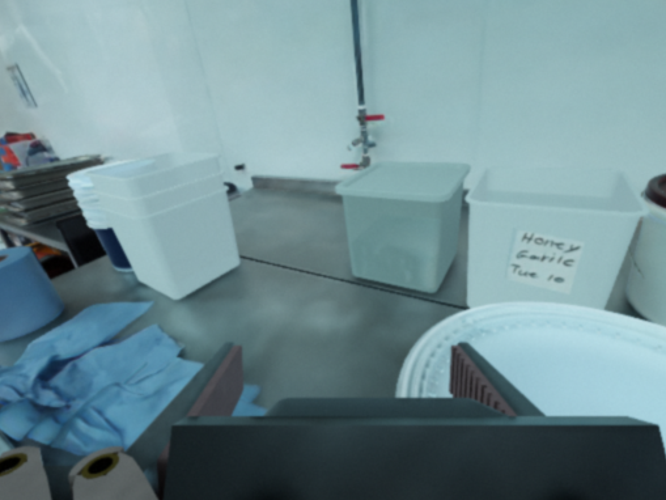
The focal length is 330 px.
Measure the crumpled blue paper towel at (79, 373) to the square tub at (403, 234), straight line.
Around 65.0 cm, point to point.
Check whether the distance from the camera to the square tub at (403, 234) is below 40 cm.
No
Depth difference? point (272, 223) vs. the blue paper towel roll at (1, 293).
50.0 cm farther.
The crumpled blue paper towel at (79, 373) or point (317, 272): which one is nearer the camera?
The crumpled blue paper towel at (79, 373) is closer to the camera.
